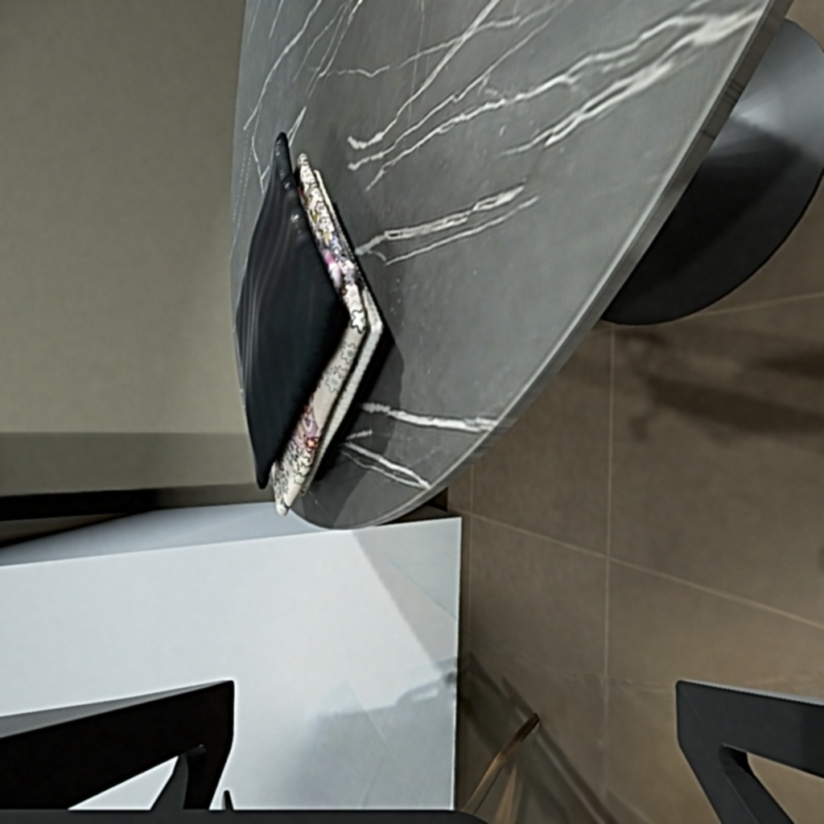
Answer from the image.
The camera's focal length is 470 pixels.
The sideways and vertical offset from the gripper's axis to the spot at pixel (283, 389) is 12.5 cm to the left and 10.6 cm up.
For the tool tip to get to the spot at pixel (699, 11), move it 10.5 cm to the right, 23.1 cm up and 6.9 cm forward.
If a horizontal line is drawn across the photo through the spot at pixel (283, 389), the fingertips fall below it.
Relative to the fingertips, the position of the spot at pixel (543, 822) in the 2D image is lower.
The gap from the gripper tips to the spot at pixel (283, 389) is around 35.4 cm.
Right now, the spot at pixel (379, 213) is 41.9 cm from the gripper tips.
